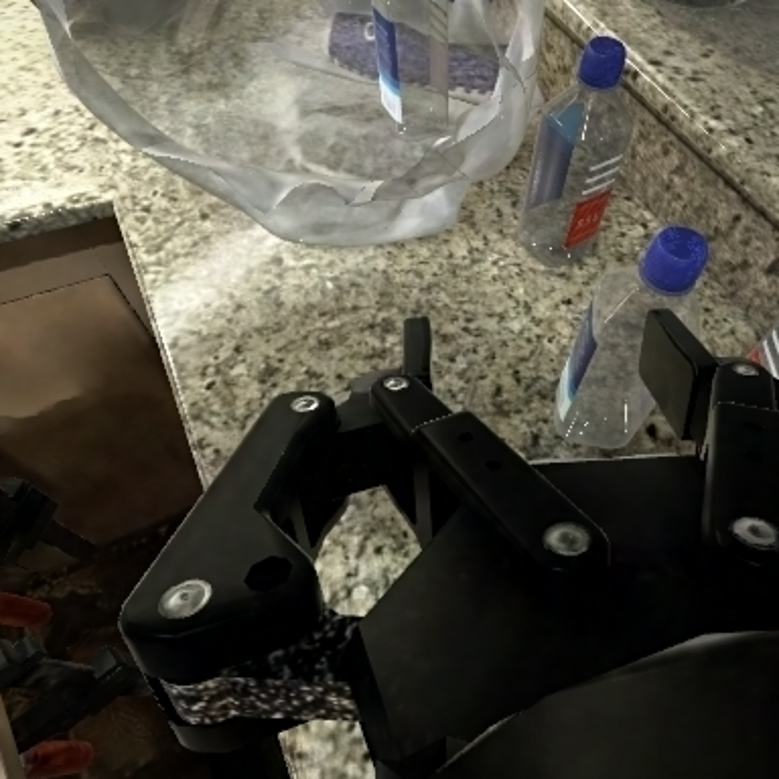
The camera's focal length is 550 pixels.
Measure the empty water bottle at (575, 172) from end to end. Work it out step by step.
Physical size ~ 15.2 cm
Endpoints: (557, 267), (593, 87)
Size in pixels = sqrt((593 - 557)**2 + (267 - 87)**2) = 184 px
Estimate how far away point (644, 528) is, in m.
0.083
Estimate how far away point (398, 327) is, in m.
0.468
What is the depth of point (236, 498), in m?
0.086
